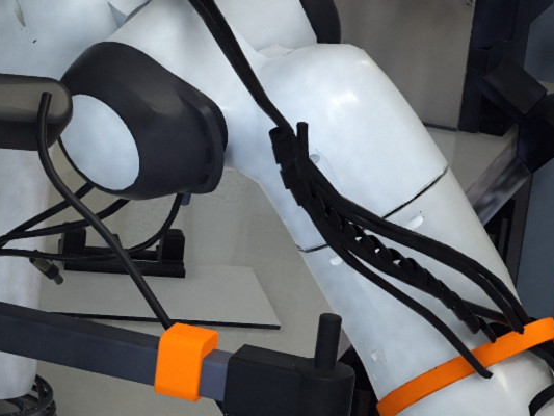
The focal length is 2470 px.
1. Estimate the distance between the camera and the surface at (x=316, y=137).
roughly 1.5 m
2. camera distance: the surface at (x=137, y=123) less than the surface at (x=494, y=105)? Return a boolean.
true
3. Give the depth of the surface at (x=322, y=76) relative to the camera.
roughly 1.5 m
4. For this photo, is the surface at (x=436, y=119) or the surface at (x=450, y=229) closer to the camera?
the surface at (x=450, y=229)
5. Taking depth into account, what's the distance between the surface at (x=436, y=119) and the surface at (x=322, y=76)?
roughly 2.1 m
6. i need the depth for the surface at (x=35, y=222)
roughly 1.7 m
